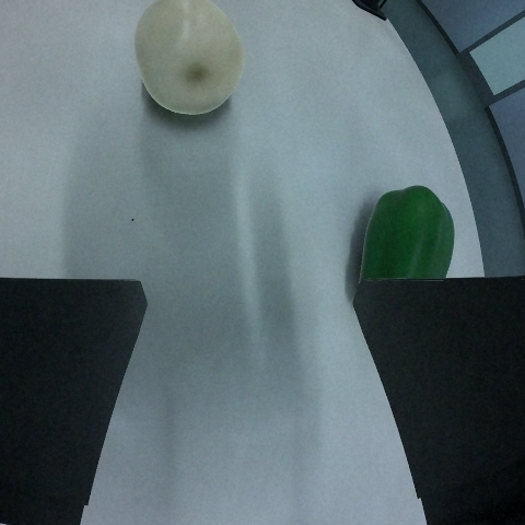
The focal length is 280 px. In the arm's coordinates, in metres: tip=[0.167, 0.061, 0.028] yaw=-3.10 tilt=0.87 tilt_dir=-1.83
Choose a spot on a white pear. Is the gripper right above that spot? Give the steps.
White pear: at (183, 56)
Going straight down, the gripper lands at: (207, 296)
Error right in the image ≈ -0.029 m
Error up in the image ≈ 0.107 m
Image right, in the arm's axes = (cos(yaw), sin(yaw)) = (cos(-3.10), sin(-3.10)) = (-0.999, -0.042)
Image up, in the arm's axes = (-sin(yaw), cos(yaw)) = (0.042, -0.999)
Move = error right * image right + error up * image up = -0.029 * (-0.999, -0.042) + 0.107 * (0.042, -0.999) = (0.033, -0.106) m
Target = tip + move = (0.167, 0.061) + (0.033, -0.106) = (0.200, -0.045) m
Distance to move = sqrt(0.033^2 + (-0.106)^2) = 0.111 m
Lined up (within 0.02 m)? 0.111 >= 0.02, so no
